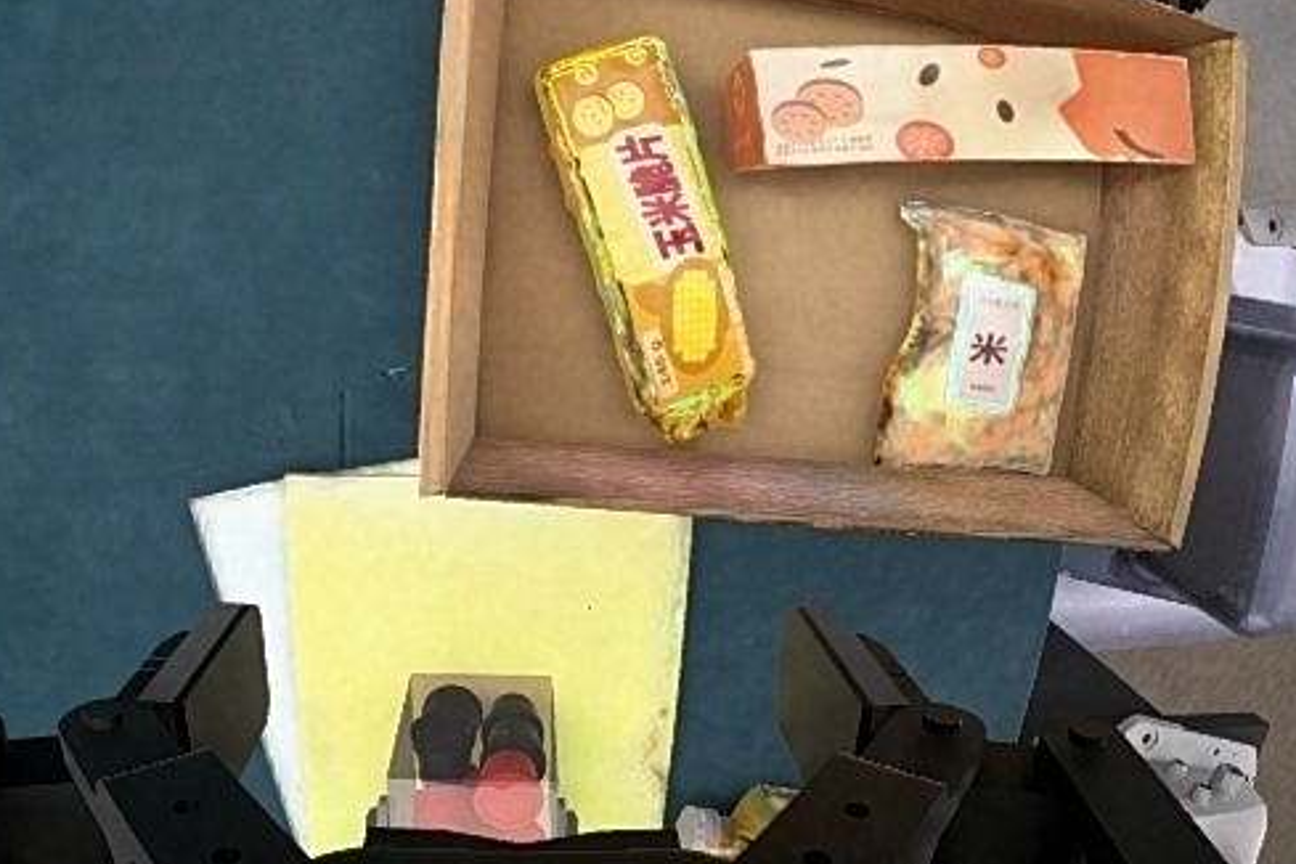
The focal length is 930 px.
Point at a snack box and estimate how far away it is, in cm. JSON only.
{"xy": [1127, 112], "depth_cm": 34.3}
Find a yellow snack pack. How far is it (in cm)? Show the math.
Location: (637, 149)
Endpoints: (591, 261), (718, 220)
Size in pixels = sqrt((718 - 591)**2 + (261 - 220)**2) = 133 px
Real size ~ 6.1 cm
Distance from the camera = focal length * real size / size in pixels = 930 * 6.1 / 133 = 42.7 cm
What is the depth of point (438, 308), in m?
0.351
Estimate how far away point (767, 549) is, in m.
0.494
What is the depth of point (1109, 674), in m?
0.628
